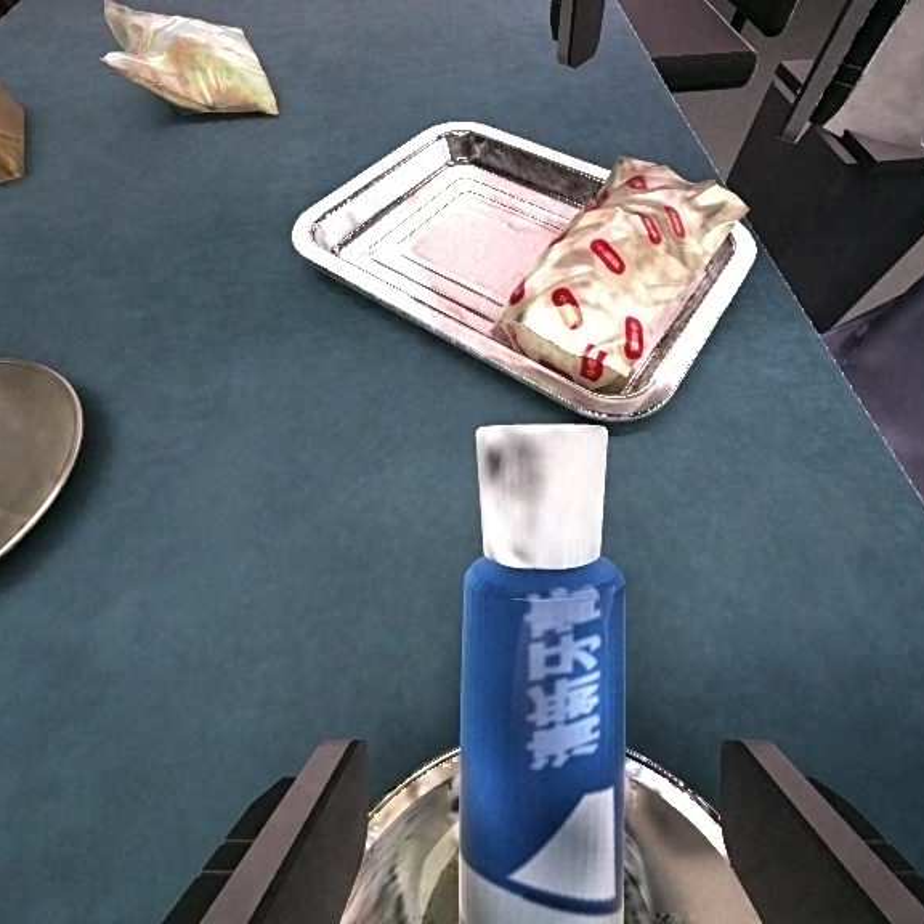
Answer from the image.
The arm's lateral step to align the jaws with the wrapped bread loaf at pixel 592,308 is 3.1 cm right.
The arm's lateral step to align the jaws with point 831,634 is 12.4 cm right.
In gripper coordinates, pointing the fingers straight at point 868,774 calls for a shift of 12.1 cm right and 5.3 cm down.
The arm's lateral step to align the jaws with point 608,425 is 4.5 cm right.
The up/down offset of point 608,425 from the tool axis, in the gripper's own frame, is 7.5 cm up.
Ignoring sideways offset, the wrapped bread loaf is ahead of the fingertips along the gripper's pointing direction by 11.0 cm.
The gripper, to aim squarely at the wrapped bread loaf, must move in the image up.
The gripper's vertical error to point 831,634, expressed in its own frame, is 1.3 cm down.
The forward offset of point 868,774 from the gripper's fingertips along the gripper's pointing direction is 6.8 cm.
